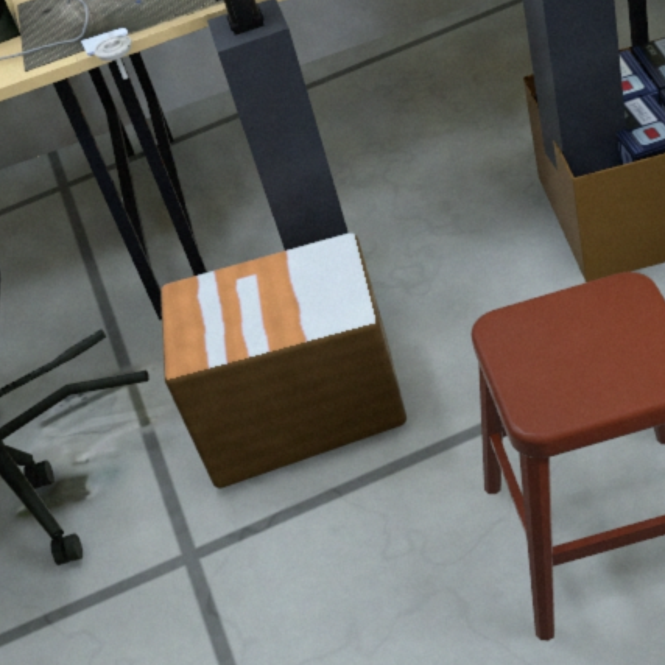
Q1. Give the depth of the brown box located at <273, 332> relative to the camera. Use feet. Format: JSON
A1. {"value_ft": 7.6}

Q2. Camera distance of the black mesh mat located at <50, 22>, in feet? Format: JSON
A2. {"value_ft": 8.3}

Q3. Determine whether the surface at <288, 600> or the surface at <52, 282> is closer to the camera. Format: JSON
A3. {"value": "surface at <288, 600>"}

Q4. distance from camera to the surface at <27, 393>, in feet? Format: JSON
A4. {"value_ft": 9.5}

